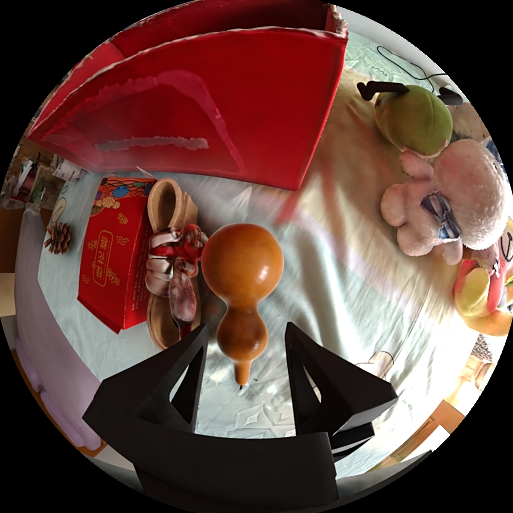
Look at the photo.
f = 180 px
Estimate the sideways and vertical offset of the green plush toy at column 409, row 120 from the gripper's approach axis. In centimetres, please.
right by 11.3, up by 14.7
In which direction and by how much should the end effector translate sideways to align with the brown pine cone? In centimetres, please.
left by 26.2
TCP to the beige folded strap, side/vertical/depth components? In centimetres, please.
left by 4.3, up by 3.9, forward by 1.2
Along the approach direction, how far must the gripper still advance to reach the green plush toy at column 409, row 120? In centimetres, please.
1.0
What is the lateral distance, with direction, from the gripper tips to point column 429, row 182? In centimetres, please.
right by 13.2
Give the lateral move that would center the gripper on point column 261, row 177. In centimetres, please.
right by 1.2
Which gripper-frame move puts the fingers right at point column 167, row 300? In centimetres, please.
left by 6.3, up by 0.5, forward by 2.4
